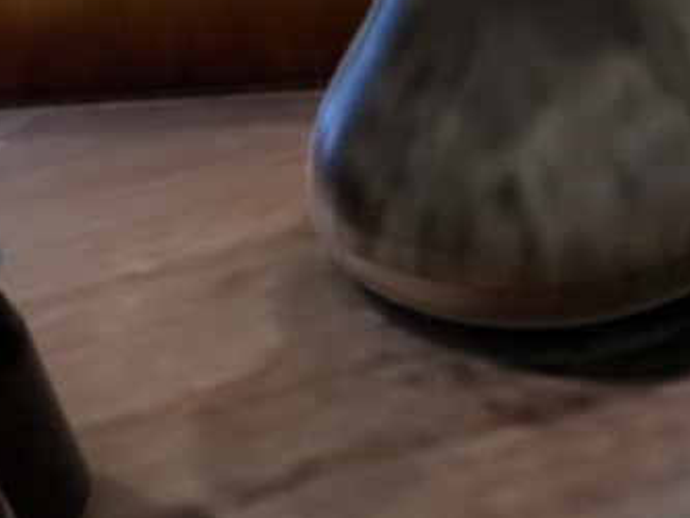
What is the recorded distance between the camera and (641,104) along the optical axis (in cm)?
12.2

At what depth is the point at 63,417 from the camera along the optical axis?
11.7cm

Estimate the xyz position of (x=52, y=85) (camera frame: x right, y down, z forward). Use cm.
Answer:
(-7.0, -4.1, 23.5)

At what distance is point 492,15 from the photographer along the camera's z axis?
0.12 m

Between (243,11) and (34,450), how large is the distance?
4.98 inches

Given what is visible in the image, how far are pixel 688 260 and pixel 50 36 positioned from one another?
0.517 ft

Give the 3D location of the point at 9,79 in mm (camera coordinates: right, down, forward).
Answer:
(-81, -43, 237)

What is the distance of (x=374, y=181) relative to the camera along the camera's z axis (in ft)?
0.43

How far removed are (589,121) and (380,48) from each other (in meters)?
0.03

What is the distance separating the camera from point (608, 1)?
0.401 ft

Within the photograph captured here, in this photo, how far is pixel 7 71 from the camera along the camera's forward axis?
23.6 cm

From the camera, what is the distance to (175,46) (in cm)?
22.0

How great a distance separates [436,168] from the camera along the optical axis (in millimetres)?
126

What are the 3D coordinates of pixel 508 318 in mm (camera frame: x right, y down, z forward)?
(21, 8, 131)

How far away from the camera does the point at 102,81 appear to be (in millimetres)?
231
